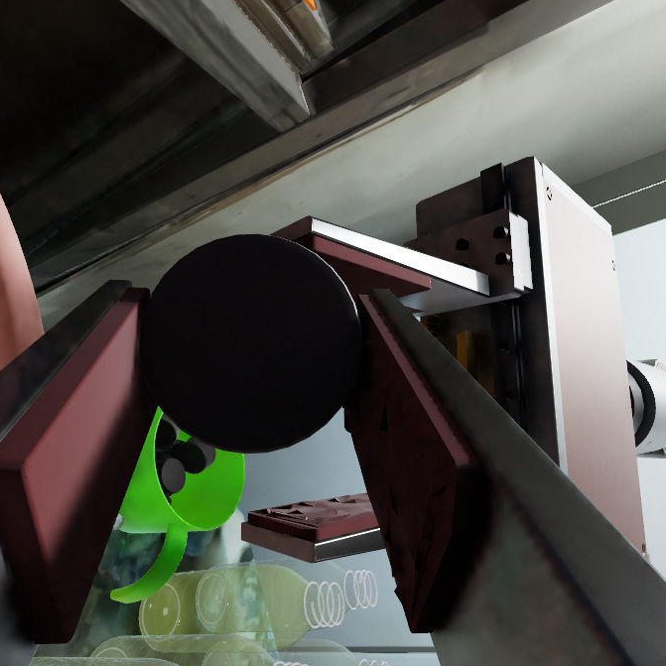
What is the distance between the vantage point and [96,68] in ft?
1.476

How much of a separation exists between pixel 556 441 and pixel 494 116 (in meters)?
0.516

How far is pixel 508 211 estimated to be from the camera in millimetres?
142

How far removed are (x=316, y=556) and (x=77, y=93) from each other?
555 millimetres

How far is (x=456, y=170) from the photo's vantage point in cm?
71.1

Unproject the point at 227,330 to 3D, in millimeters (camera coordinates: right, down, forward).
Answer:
(-15, 0, 63)

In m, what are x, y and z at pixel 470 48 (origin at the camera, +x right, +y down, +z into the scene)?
(0.106, -0.225, 0.392)

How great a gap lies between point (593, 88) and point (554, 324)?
0.562 m

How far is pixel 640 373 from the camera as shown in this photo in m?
0.216

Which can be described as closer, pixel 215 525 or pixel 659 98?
pixel 215 525

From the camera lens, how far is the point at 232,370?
6.2 cm

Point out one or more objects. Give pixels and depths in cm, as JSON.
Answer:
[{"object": "black cap", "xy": [236, 337], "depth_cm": 6.3}]

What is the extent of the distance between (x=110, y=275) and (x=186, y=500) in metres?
0.368

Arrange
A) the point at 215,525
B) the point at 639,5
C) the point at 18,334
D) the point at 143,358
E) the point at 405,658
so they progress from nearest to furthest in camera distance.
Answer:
the point at 143,358
the point at 18,334
the point at 215,525
the point at 639,5
the point at 405,658

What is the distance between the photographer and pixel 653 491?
0.560 metres

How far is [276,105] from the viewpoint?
1.265 feet

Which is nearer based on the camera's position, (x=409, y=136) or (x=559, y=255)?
(x=559, y=255)

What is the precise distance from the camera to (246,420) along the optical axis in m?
0.061
